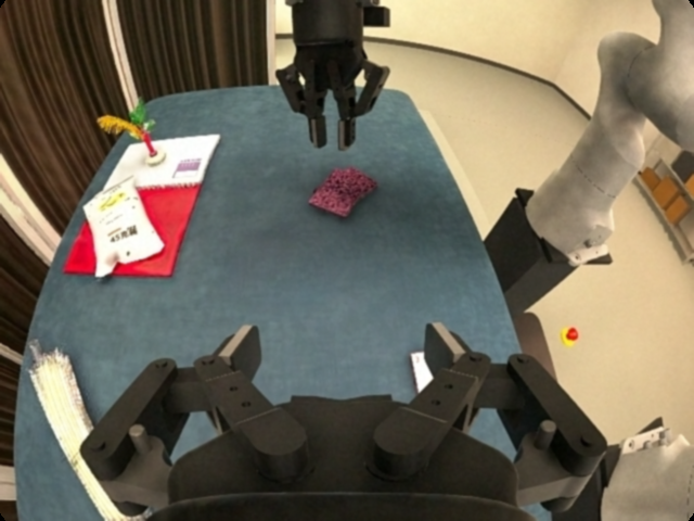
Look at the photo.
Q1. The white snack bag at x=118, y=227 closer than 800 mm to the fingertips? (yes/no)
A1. Yes.

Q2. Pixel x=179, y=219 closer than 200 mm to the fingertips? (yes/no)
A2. No.

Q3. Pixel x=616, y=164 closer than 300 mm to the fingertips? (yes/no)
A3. No.

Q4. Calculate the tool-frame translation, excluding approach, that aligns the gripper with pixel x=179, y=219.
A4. Left by 244 mm; up by 60 mm.

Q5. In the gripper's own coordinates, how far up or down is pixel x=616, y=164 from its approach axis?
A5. Up by 154 mm.

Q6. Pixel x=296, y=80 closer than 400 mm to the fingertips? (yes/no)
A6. Yes.

